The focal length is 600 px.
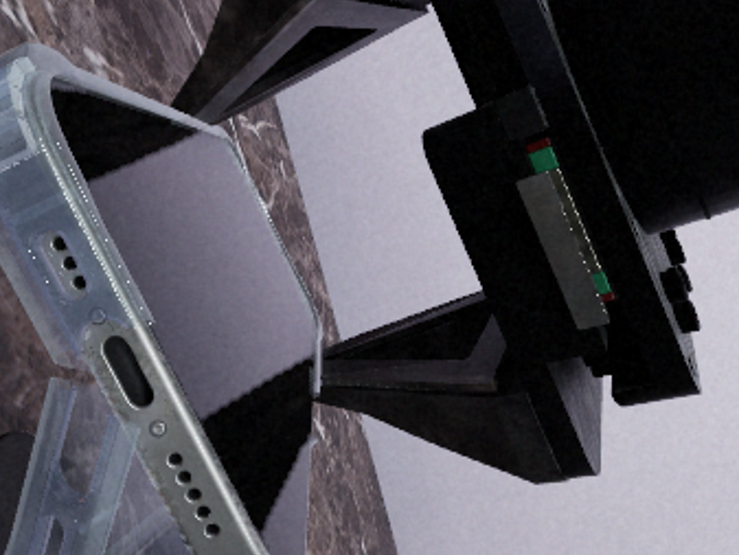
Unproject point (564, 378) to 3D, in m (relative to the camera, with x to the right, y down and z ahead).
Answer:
(0.037, 0.019, 0.118)

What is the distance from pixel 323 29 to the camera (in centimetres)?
15.4

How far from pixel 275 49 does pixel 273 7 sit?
0.012 m

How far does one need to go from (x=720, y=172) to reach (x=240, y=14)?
0.093 metres

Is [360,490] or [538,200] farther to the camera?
[360,490]

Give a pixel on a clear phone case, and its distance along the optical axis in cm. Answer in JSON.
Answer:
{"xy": [9, 115], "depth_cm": 5.7}

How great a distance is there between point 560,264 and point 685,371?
0.027 m

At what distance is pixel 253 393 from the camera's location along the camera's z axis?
0.093m

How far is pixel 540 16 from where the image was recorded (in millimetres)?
92

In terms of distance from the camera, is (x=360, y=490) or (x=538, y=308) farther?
(x=360, y=490)

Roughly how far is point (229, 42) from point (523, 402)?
9.4 cm

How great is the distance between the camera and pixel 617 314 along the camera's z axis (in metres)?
0.109

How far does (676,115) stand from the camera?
9.4 centimetres

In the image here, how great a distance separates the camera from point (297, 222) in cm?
49.0

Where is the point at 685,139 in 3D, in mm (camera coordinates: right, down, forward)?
(49, -22, 95)

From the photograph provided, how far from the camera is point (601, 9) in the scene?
96 mm

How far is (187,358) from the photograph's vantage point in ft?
0.238
